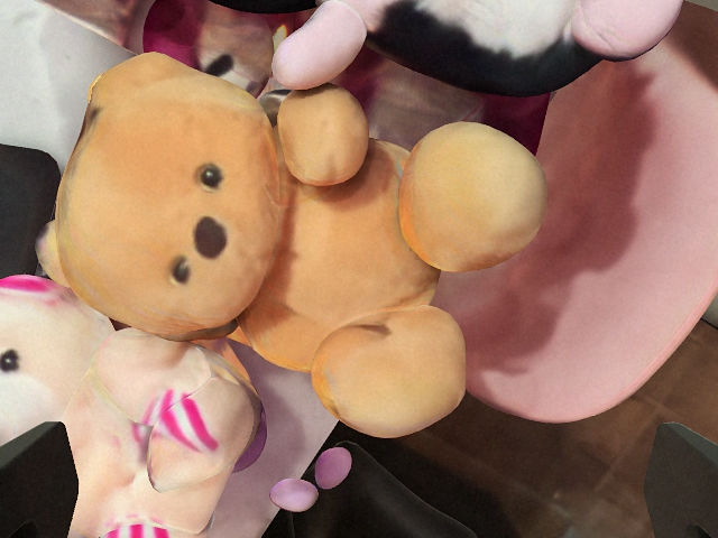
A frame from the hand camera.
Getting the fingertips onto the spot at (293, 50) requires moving 0.028 m to the left, 0.013 m up and 0.221 m forward.
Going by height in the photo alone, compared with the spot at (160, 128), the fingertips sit lower.
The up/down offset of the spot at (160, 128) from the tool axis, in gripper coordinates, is 0.024 m down.
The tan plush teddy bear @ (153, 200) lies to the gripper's left.
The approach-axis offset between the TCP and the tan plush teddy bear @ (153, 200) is 0.216 m.
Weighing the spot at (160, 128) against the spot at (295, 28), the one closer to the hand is the spot at (160, 128).
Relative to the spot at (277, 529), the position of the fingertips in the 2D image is higher.
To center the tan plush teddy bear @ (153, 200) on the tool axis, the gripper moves 0.092 m to the left and 0.050 m down.
